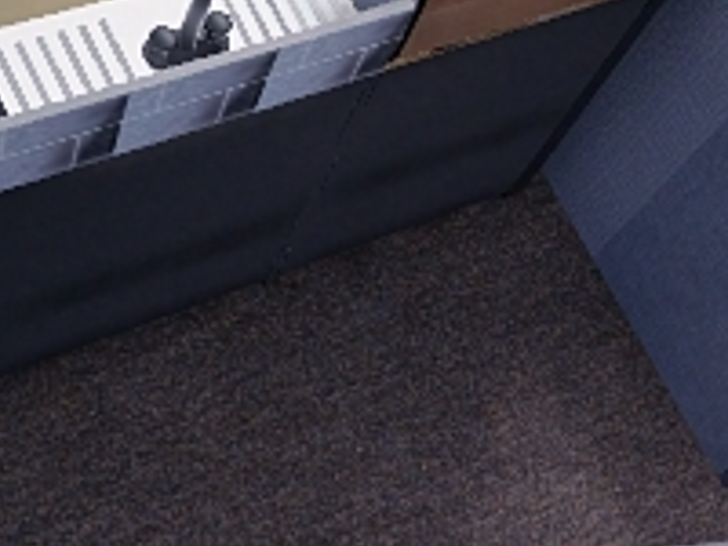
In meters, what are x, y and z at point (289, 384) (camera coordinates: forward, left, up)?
(2.030, 0.082, -0.125)

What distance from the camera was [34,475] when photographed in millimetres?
1921

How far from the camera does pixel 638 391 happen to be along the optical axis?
2137 millimetres

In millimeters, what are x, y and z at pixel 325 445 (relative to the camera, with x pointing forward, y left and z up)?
(2011, 41, -193)

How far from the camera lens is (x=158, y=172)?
1.618 metres

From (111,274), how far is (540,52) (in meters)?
0.474

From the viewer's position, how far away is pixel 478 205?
218.4 cm

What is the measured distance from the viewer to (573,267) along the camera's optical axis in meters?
2.183

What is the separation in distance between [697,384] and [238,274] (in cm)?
55.3

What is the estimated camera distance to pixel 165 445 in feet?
6.454

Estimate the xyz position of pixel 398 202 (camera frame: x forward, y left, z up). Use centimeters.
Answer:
(201.3, -4.0, 7.9)

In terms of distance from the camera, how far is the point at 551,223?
7.218 ft

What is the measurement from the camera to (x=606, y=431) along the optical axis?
2.104 m

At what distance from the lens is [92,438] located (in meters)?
1.951
